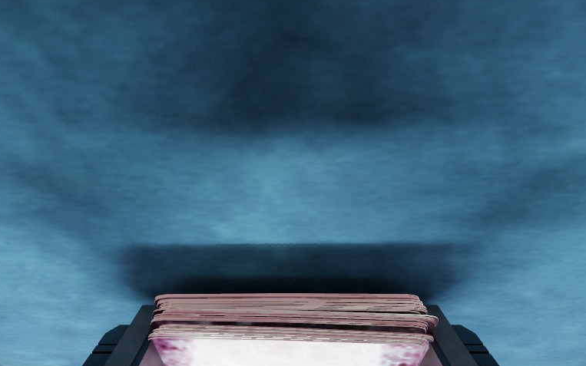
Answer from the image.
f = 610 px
- Range to the point at (240,256)? In m, please.
- 0.13 metres.
- Distance of the point at (231,71) from the lens? In m, please.
- Estimated at 0.09 metres.
- How far away from the viewer does the point at (248,248) sit? In m, please.
- I'd say 0.13 metres.
- Can you tell how far the point at (214,222) is from the camera? In m, please.
- The depth is 0.12 metres.
- Not the pixel distance, the real one: how far is the point at (441,163) from the point at (248,248)? In m, please.
- approx 0.05 metres
- Depth check: which is nearer the camera, the point at (222,140) or the point at (115,333)?
- The closer one is the point at (222,140).
- What's the range from the camera to the point at (441,163)? In m, please.
- The camera is 0.10 metres from the point at (441,163).
